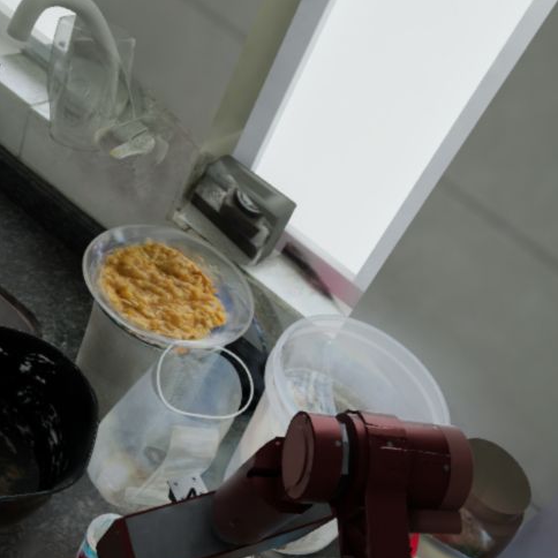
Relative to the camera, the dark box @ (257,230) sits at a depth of one hundred ten centimetres.
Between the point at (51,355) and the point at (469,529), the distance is fifty-two centimetres.
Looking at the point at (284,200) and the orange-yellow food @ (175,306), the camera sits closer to the orange-yellow food @ (175,306).
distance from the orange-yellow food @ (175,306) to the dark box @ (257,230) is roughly twenty centimetres
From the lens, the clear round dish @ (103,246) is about ninety-seven centimetres away.
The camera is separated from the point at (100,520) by eighty-six centimetres.
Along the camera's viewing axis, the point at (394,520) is forty centimetres out.
